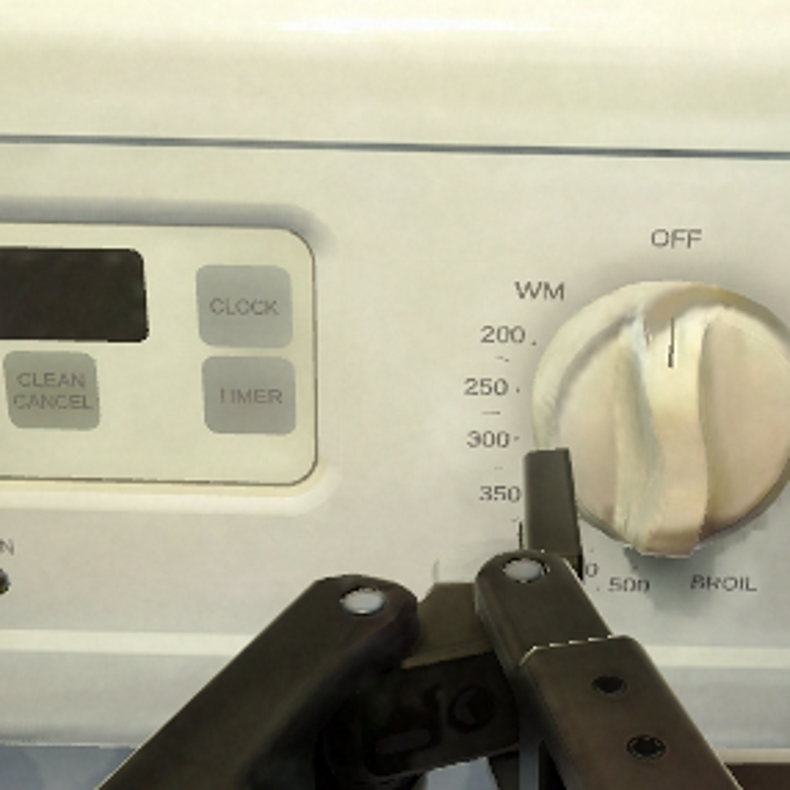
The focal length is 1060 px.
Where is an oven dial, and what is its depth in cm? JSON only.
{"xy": [711, 448], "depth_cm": 20.5}
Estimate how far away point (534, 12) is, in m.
0.188
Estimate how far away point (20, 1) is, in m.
0.189
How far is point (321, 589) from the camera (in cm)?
12.0
